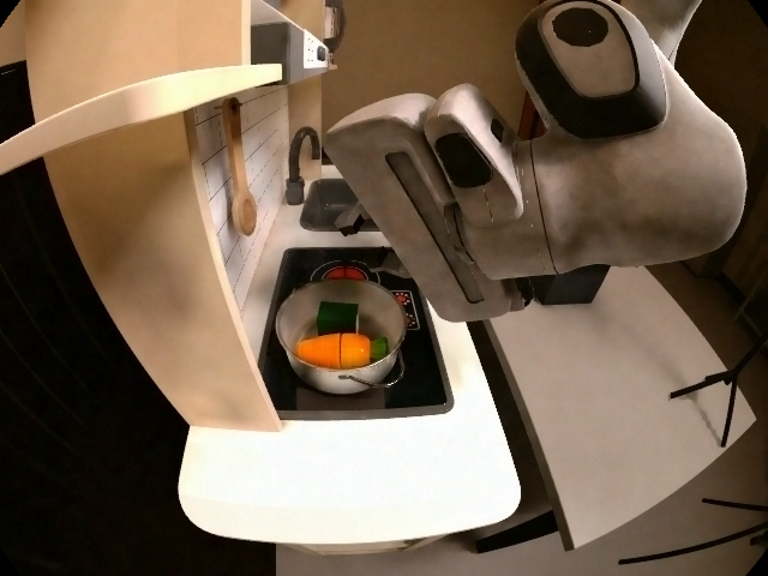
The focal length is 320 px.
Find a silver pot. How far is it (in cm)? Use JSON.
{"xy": [390, 311], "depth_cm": 32.5}
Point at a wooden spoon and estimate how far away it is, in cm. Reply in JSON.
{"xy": [233, 124], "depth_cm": 25.0}
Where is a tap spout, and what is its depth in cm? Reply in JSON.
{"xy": [295, 153], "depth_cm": 53.2}
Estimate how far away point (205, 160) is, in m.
0.24
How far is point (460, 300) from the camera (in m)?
0.26
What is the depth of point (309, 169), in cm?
68.3
